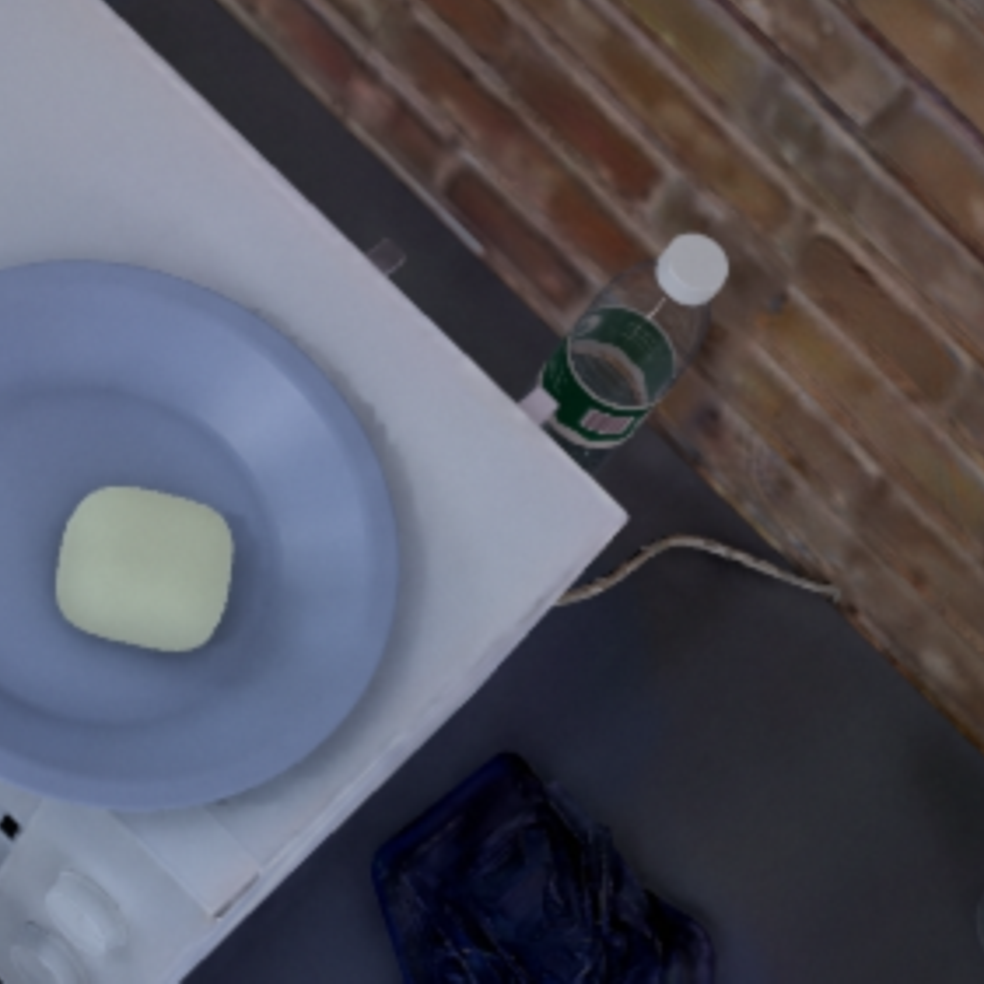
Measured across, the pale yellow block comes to 0.08 metres.
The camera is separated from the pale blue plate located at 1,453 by 1.57 metres.
